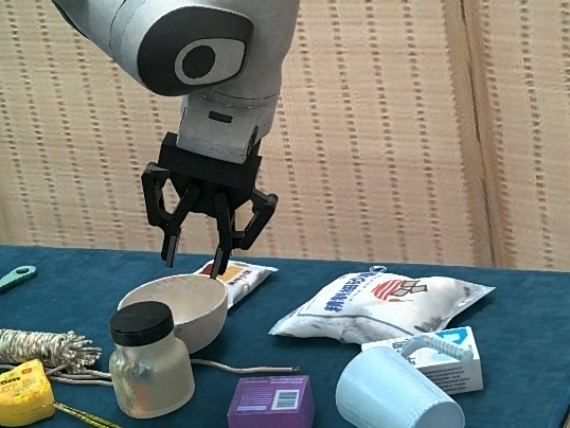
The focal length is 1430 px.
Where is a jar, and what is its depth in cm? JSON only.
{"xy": [164, 374], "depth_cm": 143.3}
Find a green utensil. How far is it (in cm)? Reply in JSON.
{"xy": [16, 278], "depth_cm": 177.6}
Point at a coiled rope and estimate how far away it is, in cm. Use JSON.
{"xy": [10, 349], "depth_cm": 157.5}
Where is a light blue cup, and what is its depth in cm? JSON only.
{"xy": [366, 393], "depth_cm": 131.3}
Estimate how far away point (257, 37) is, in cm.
127.5
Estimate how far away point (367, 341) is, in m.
1.496
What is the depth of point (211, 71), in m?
1.242
